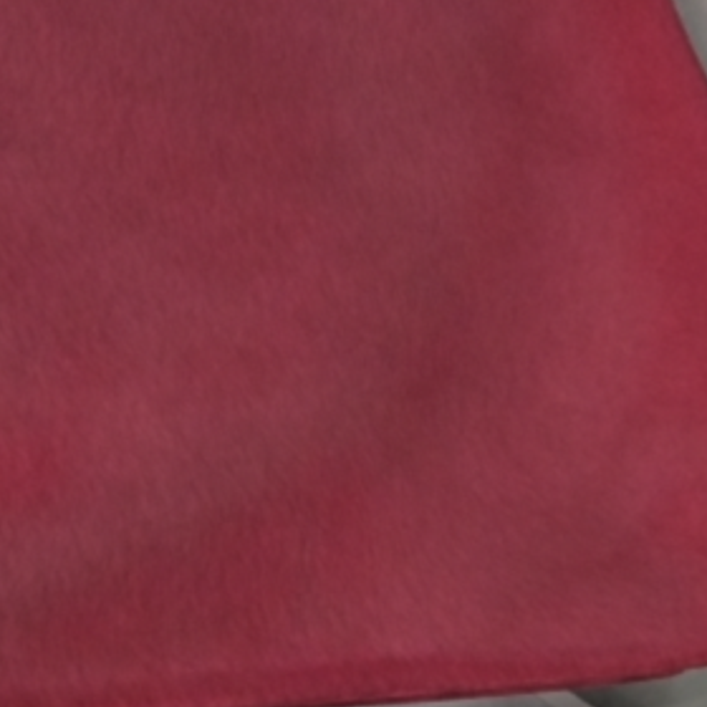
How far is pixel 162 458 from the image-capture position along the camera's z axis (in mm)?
254

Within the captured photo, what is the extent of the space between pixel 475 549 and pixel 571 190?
10.4 cm

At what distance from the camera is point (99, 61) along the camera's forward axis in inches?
11.45

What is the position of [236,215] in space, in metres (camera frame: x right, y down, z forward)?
(-0.020, -0.023, 0.304)

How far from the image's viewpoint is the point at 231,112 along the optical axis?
317 mm

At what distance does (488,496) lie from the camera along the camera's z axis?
31.8 centimetres

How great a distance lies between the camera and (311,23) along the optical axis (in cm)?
34.8

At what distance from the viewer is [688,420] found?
0.34 meters

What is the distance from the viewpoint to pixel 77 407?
0.811 ft

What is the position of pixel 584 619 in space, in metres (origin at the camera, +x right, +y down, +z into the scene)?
(0.038, 0.044, 0.294)

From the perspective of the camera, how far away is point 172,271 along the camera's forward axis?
0.935 ft

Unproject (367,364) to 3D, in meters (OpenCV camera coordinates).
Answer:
(0.002, 0.002, 0.311)

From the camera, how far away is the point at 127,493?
0.800 ft

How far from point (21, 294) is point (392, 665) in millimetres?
76
